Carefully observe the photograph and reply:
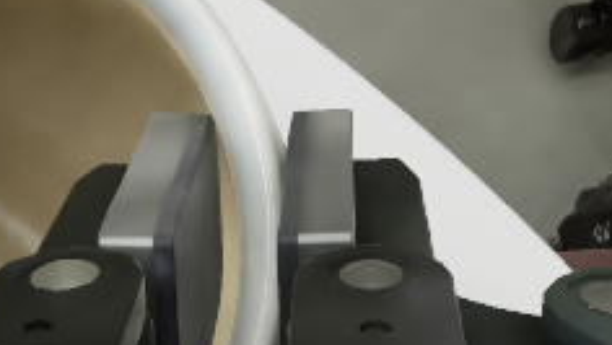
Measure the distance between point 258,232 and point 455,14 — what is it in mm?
955

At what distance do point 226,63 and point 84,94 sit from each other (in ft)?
0.257

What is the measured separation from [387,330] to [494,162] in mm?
965

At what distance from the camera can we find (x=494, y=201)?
27.1cm

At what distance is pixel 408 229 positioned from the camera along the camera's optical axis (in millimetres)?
121

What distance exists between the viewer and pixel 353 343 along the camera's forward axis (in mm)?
92

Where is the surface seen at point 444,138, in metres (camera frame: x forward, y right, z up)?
(1.046, 0.112, 0.027)

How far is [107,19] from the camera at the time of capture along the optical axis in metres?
0.185

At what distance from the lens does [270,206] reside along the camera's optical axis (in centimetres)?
12.9

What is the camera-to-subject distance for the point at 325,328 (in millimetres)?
95

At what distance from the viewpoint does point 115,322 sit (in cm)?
9.5

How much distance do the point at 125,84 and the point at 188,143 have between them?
6.9 centimetres

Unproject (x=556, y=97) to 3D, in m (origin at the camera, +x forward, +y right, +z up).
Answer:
(1.065, 0.206, 0.062)

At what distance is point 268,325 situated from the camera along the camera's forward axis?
125mm

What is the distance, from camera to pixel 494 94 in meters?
1.058

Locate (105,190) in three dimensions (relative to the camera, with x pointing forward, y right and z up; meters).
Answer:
(0.132, -0.020, -0.002)
